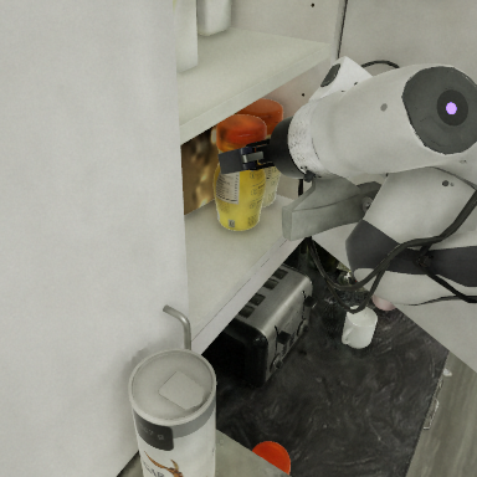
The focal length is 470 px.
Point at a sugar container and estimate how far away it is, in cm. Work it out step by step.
Position in the image: (170, 450)
Endpoints: (132, 412), (214, 412)
Span in pixels = 214 − 132 = 82 px
Real span ≈ 7.1 cm
Distance = focal length × real span / span in pixels = 470 × 7.1 / 82 = 40.7 cm
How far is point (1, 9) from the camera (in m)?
0.236
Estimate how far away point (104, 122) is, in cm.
32.1
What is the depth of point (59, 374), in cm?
37.4
